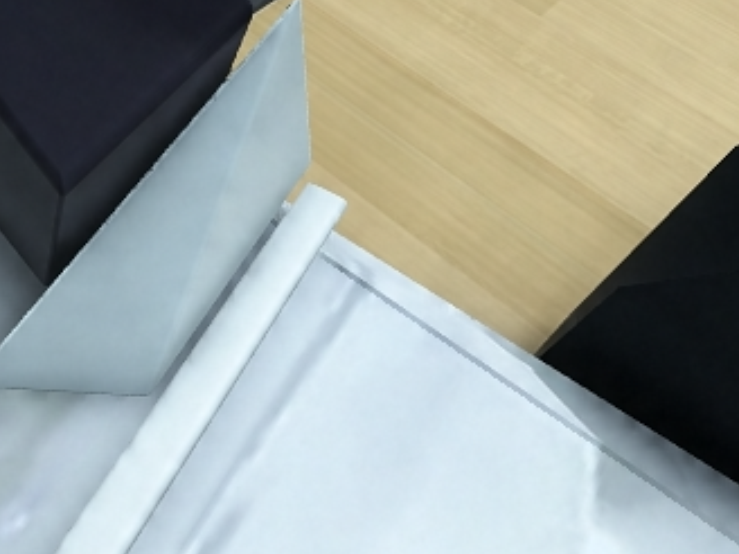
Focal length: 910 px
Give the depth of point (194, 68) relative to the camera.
11.4 centimeters.
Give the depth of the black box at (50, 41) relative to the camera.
11.4 centimeters.
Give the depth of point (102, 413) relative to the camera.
14.7 centimeters.
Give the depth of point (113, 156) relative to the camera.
11.6 centimeters.
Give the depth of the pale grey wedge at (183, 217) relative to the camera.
13.1 centimeters.
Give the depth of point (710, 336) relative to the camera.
17.3 centimeters.
